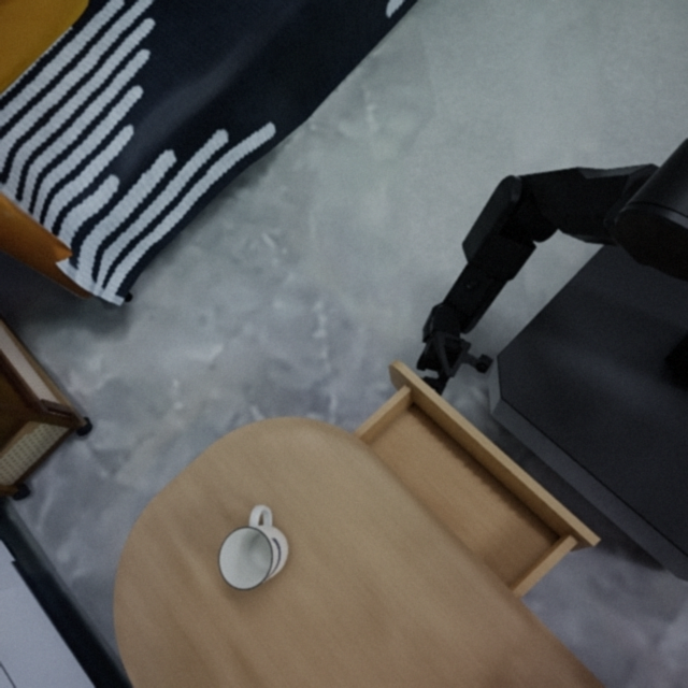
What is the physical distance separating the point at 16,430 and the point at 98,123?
883 mm

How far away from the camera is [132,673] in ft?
2.379

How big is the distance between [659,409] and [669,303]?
0.710 ft

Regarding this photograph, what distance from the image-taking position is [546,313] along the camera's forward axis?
976 millimetres

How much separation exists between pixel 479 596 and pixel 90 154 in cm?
125.7

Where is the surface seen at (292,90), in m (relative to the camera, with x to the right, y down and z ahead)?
(-0.155, -0.769, 1.428)

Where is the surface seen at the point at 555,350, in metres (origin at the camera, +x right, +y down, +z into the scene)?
(0.426, 0.014, 0.949)

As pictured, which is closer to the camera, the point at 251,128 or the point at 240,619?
the point at 240,619

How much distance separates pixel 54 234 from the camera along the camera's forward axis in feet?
3.783

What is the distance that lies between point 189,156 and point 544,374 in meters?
1.051

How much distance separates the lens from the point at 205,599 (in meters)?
0.738

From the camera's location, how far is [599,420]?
0.893 meters

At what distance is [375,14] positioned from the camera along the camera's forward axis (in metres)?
1.492

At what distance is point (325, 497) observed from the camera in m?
0.750

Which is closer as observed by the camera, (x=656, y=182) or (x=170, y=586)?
(x=656, y=182)

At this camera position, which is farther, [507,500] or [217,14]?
[217,14]

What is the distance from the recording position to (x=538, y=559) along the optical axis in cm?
75.8

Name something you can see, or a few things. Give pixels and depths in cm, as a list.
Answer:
- white mug [241, 569]: 69.9 cm
